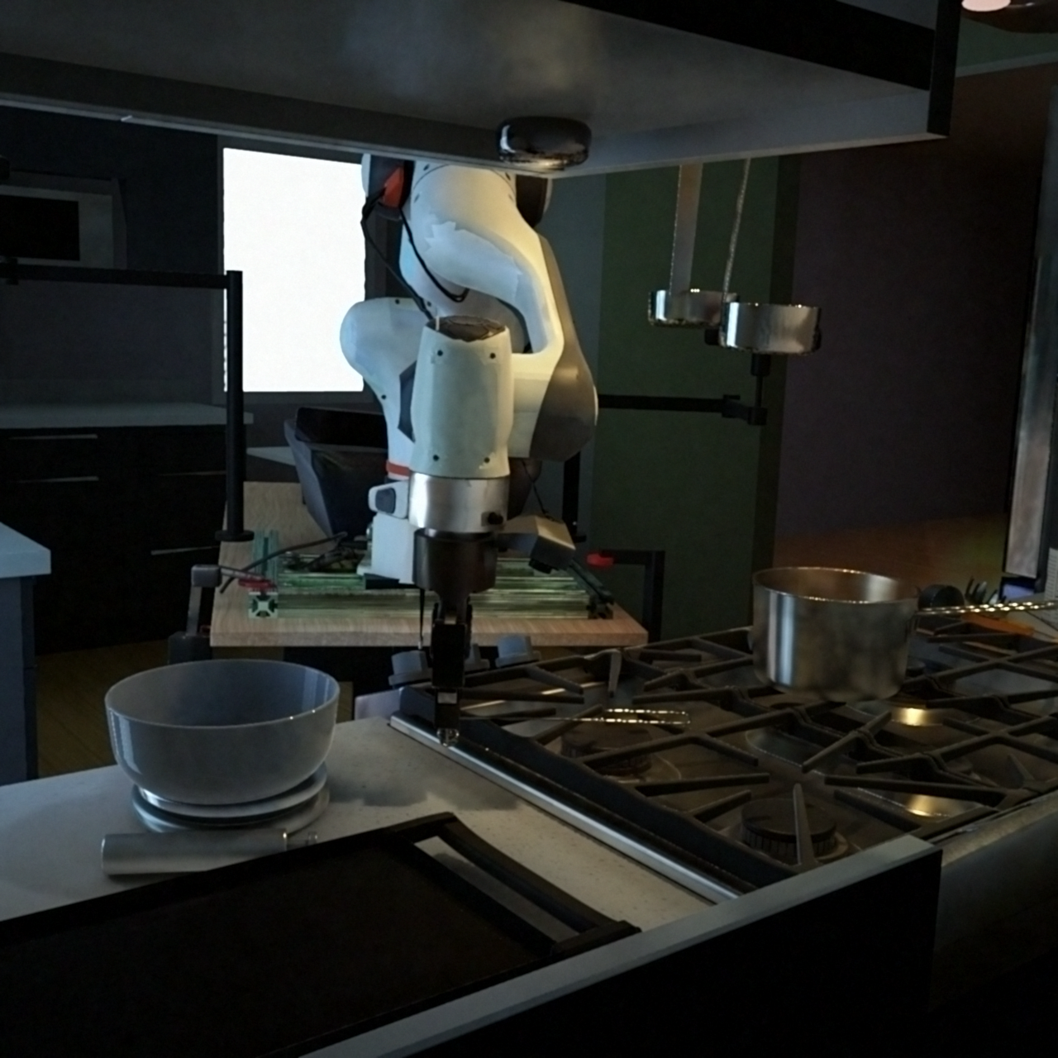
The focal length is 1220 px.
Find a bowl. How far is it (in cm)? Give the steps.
Position in the image: (189, 752)
Edge pixels: (110, 731), (333, 731)
Size in the image = 333 − 110 = 223 px
Physical size ≈ 16.3 cm
Distance = focal length × physical size / size in the image = 1220 × 16.3 / 223 = 89.2 cm
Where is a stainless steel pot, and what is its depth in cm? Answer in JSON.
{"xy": [861, 626], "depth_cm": 118.0}
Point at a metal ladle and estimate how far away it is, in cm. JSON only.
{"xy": [799, 321], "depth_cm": 80.2}
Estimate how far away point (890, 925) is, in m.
0.706
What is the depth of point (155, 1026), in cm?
65.4
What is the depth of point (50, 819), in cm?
96.7
